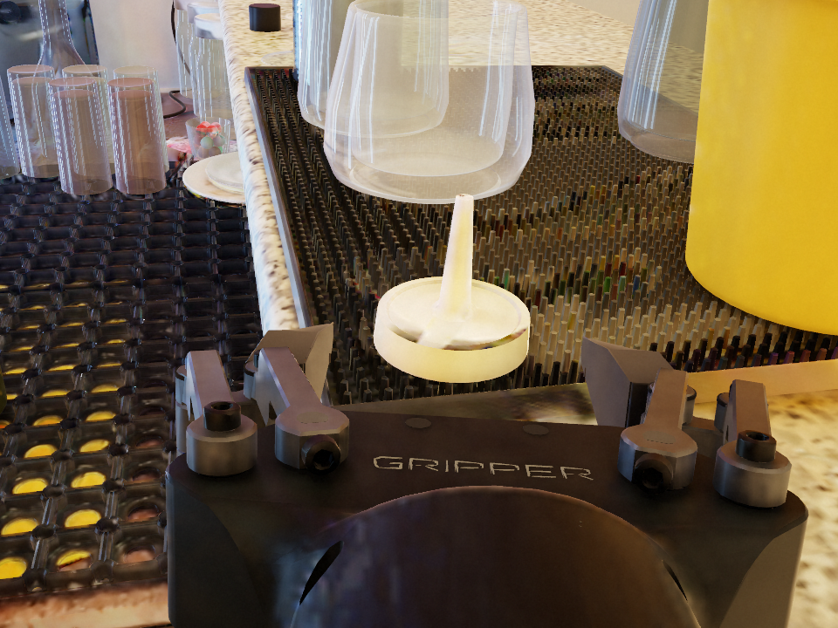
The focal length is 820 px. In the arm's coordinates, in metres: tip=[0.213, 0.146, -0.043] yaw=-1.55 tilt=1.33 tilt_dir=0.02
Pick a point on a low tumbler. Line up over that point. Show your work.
Low tumbler: at (443, 122)
Going straight down, the gripper lands at: (447, 429)
Gap right in the image ≈ -0.004 m
Gap up in the image ≈ 0.147 m
Image right, in the arm's axes = (cos(yaw), sin(yaw)) = (cos(-1.55), sin(-1.55)) = (0.021, -1.000)
Image up, in the arm's axes = (-sin(yaw), cos(yaw)) = (1.000, 0.021)
Move = gap right × image right + gap up × image up = -0.004 × (0.021, -1.000) + 0.147 × (1.000, 0.021) = (0.147, 0.007) m
Goal = tip + move = (0.213, 0.146) + (0.147, 0.007) = (0.360, 0.153) m
Distance to move = √(0.147² + 0.007²) = 0.147 m
Lined up already (within 0.02 m)? 0.147 ≥ 0.02, so no
